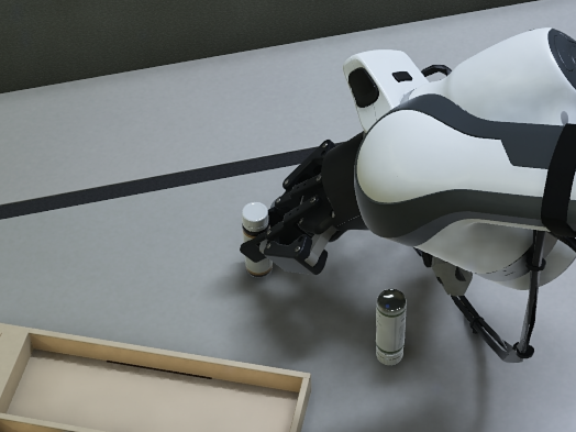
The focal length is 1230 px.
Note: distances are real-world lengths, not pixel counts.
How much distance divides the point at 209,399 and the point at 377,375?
0.143 metres

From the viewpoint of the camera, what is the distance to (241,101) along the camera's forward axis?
126.2 cm

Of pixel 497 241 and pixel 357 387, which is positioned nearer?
pixel 497 241

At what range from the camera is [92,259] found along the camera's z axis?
1.134 m

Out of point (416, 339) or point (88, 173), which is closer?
point (416, 339)

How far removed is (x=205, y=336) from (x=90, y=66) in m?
0.367

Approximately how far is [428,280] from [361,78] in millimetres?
235

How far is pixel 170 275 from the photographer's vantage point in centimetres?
111.8

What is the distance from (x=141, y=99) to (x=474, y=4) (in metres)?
0.378

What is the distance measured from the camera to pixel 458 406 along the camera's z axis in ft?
3.333

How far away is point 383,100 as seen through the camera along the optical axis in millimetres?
935

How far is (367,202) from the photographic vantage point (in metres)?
0.800

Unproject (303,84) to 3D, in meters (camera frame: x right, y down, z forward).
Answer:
(0.017, -0.137, 1.275)

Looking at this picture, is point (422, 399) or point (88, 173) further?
point (88, 173)

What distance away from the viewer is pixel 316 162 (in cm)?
106.6

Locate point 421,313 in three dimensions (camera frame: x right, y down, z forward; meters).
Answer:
(0.117, 0.086, 1.079)

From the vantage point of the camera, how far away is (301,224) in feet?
3.344
